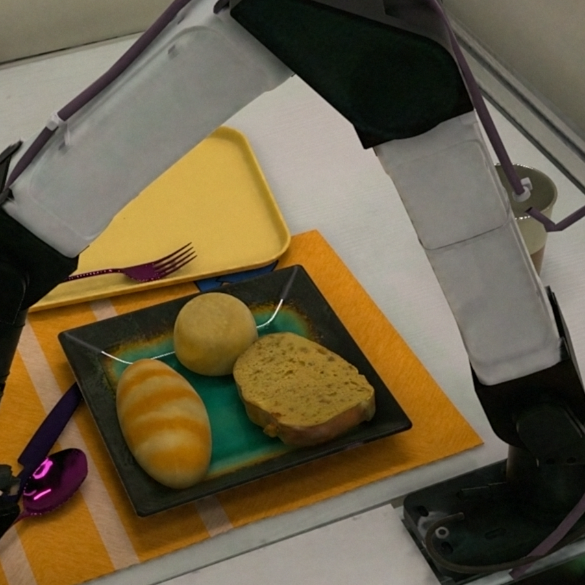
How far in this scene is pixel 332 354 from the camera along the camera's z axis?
3.440 ft

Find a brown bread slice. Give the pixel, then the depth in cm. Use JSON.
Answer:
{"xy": [310, 391], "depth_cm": 101.8}

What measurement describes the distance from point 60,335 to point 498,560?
381 mm

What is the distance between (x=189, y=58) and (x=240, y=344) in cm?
37.6

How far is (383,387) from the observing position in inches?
40.72

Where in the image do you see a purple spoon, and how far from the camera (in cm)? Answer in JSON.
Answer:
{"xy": [59, 481], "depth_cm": 100.1}

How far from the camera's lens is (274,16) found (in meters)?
0.68

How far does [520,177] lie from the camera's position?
115.8 centimetres

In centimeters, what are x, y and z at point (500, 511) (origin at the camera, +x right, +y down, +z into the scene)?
(14.0, 14.8, 95.5)

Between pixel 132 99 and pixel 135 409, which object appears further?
pixel 135 409

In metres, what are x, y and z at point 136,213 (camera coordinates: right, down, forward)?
(-0.139, -0.070, 1.251)

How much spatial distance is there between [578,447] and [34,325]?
46.9cm

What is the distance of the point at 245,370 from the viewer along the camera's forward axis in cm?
104.7

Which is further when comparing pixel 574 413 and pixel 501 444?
pixel 501 444

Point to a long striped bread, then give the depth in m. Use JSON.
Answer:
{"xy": [165, 439], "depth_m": 0.977}

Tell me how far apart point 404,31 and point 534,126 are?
2.331ft

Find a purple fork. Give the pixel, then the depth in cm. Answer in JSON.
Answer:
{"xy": [131, 272], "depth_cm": 117.7}

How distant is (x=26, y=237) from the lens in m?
0.78

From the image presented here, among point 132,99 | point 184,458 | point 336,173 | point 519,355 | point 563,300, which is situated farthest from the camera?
point 336,173

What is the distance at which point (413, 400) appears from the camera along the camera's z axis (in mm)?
1059

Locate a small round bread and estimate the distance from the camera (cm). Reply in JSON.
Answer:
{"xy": [208, 349], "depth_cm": 105.5}

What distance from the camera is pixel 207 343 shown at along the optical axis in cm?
105.4
